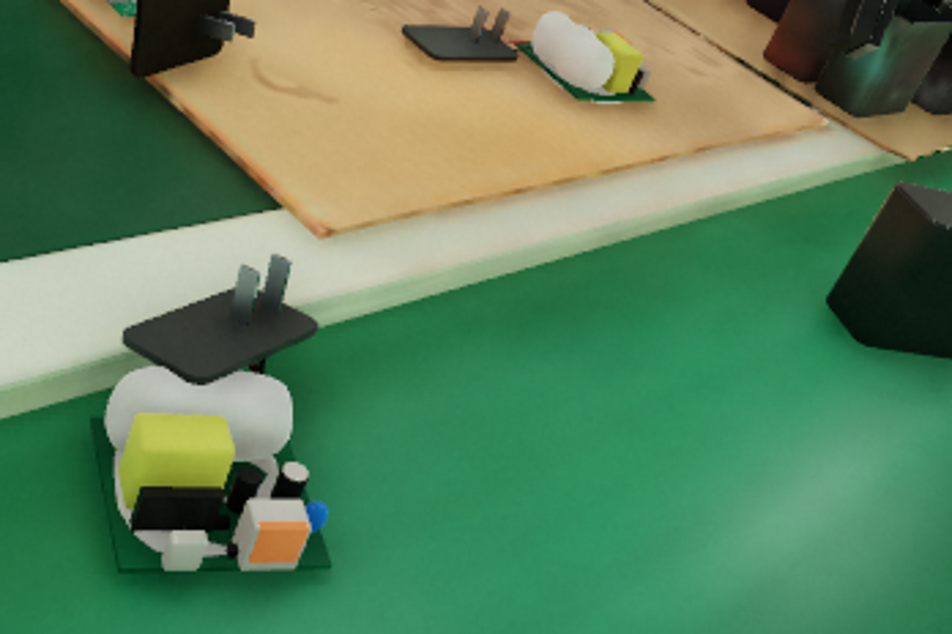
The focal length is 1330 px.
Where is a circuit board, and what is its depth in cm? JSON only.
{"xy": [165, 6], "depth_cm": 43.2}
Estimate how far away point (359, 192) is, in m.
0.42
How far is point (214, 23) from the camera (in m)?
0.45
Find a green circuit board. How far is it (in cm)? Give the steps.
Location: (214, 444)
Edges: (90, 422), (292, 412)
Size in the image = sqrt((292 - 90)**2 + (422 - 412)**2) = 202 px
Actual size ~ 4.7 cm
Depth = focal length * actual size / size in the image = 1330 * 4.7 / 202 = 30.9 cm
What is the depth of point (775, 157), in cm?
57.8
